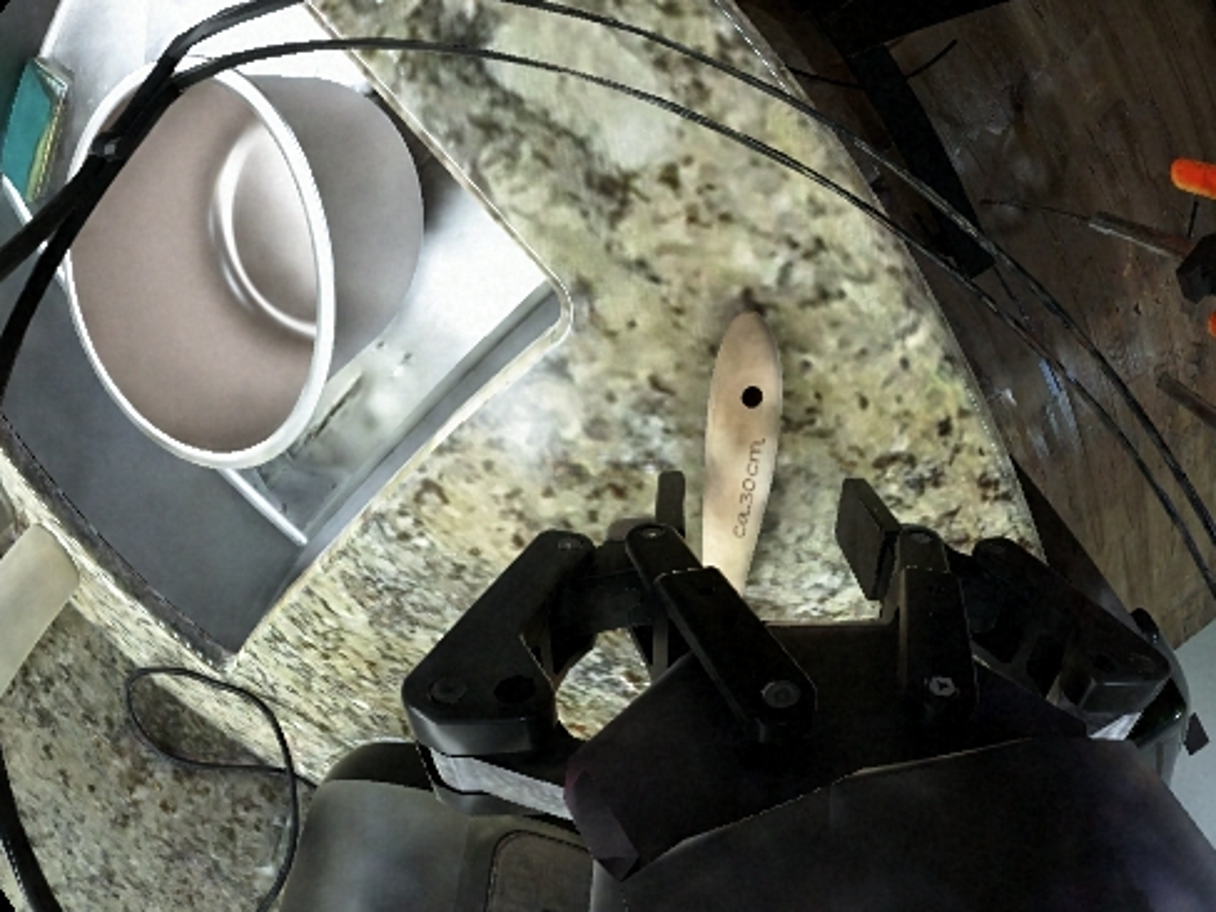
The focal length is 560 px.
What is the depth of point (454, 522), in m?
0.21
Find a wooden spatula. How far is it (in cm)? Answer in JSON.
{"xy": [731, 437], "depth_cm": 16.5}
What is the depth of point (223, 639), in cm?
30.1
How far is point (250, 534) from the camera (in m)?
0.37
